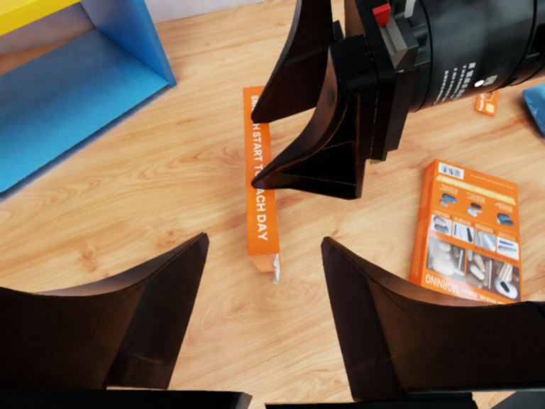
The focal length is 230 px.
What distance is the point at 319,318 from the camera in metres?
0.242

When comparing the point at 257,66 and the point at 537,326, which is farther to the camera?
the point at 257,66

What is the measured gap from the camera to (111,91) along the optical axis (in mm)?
348

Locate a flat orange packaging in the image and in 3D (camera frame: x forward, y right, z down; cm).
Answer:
[482,103], at (37.0, 34.1, -16.4)

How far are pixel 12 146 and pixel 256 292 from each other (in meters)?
0.375

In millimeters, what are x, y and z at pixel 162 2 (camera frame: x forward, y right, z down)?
(415, -199, -367)

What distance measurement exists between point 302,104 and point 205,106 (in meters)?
0.216

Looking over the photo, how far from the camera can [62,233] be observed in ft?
0.891

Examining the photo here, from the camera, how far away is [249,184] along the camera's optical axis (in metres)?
0.189

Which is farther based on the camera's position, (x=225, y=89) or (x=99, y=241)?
(x=225, y=89)

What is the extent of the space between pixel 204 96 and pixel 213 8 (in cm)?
23.4

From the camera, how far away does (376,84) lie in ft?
0.241

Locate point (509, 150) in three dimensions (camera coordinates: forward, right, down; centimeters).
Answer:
(33.7, 34.9, -8.0)

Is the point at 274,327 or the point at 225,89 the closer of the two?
the point at 274,327

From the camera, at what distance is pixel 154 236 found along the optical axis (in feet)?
0.894

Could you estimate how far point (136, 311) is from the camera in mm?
74

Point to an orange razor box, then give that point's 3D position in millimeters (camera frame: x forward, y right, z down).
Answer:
(265, 224), at (175, -5, 15)

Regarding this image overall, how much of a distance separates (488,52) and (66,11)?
574 mm

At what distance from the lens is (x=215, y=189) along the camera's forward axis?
0.299 metres
